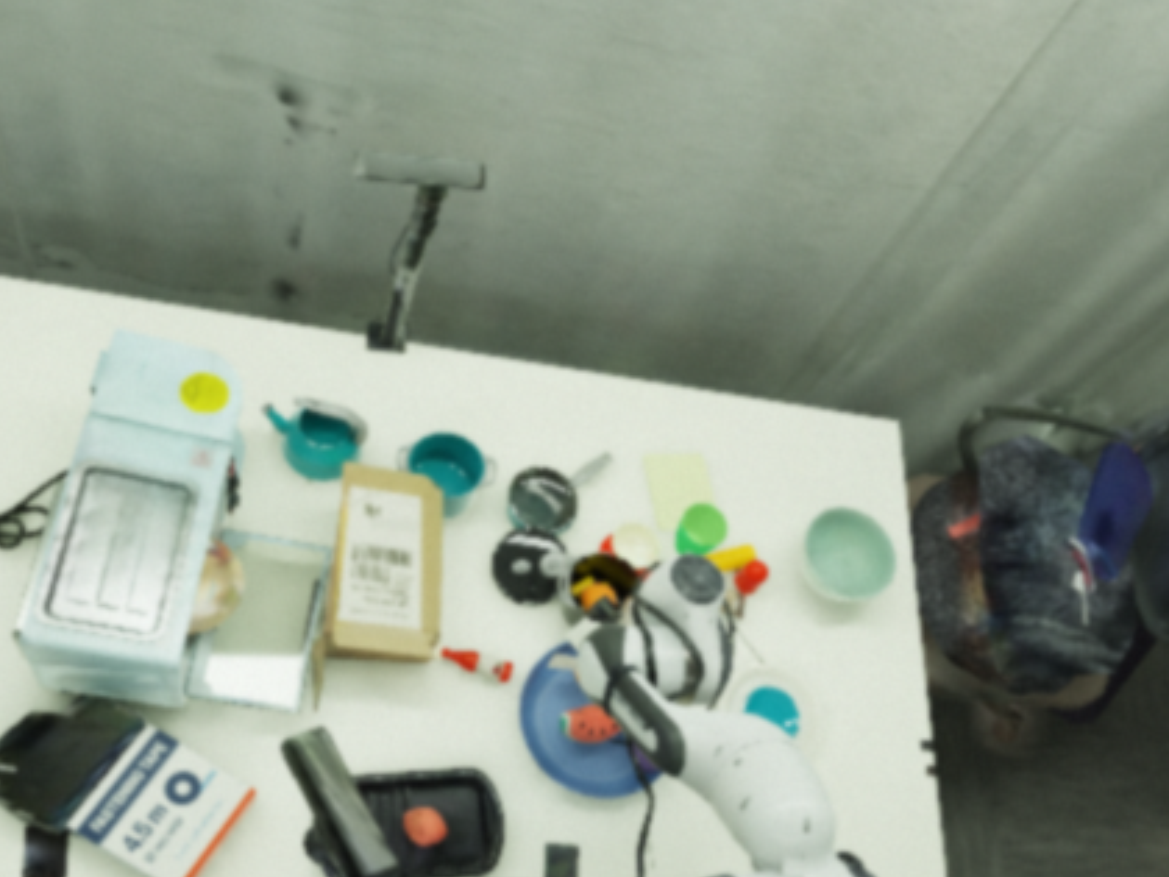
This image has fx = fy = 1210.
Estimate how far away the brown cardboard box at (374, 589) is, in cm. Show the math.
Real size: about 15.4 cm
Edge pixels: (328, 586), (441, 594)
Apparent size = sqrt((441 - 328)^2 + (594 - 586)^2) = 113 px
Distance from the camera = focal length * real size / apparent size = 1210 * 15.4 / 113 = 164.9 cm
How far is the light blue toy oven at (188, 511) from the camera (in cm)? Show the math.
Real size: about 47.1 cm
Edge pixels: (149, 703), (220, 356)
Apparent size = sqrt((220 - 149)^2 + (703 - 356)^2) = 354 px
Distance from the camera = focal length * real size / apparent size = 1210 * 47.1 / 354 = 161.0 cm
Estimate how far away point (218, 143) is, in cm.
189.1
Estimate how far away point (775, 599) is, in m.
2.01
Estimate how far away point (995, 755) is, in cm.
295.0
